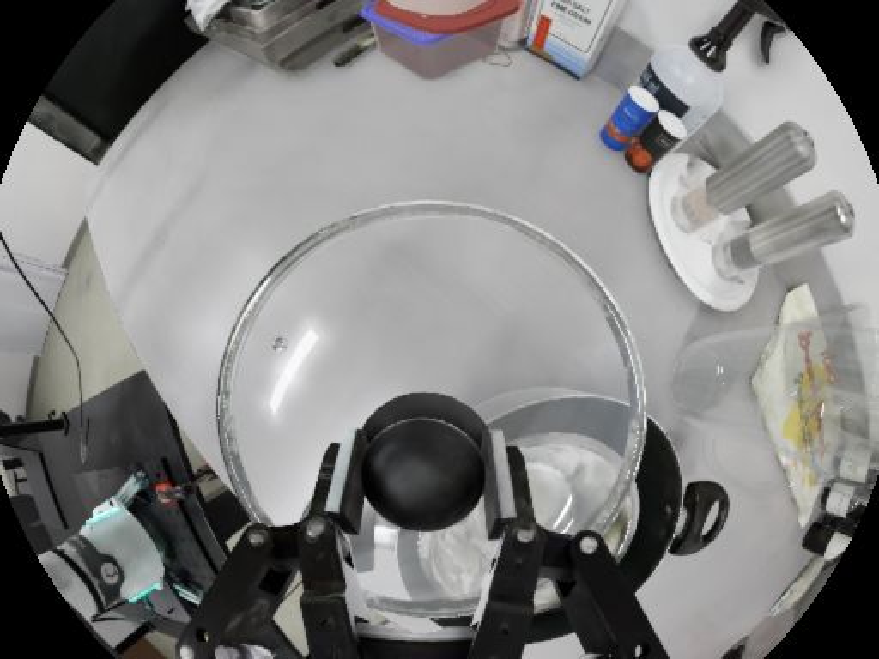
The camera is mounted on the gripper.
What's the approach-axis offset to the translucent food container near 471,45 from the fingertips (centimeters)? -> 37
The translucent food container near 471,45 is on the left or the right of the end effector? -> right
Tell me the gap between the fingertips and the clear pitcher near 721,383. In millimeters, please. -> 278
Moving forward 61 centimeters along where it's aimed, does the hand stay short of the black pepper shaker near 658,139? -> no
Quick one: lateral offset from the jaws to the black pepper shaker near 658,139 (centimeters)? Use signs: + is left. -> -25
